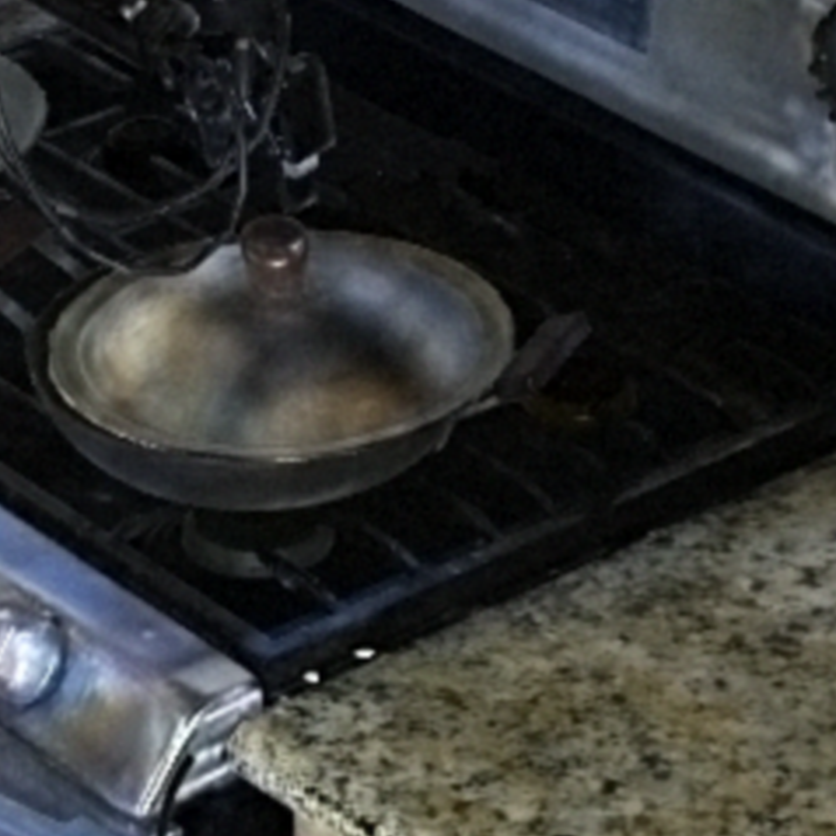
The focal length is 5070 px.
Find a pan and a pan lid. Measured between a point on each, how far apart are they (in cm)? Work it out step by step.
Pan: pixel (211, 484), depth ≈ 282.6 cm
Pan lid: pixel (176, 372), depth ≈ 285.3 cm
Difference across the image ≈ 6.6 cm
Depth difference = 285.3 − 282.6 = 2.7 cm
Distance = √(difference across the image² + depth difference²) = √(6.6² + 2.7²) = 7.1 cm
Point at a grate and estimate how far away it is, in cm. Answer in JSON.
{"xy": [536, 536], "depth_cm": 287.0}
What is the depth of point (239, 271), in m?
2.915
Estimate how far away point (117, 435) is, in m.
2.956
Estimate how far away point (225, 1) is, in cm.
274.5
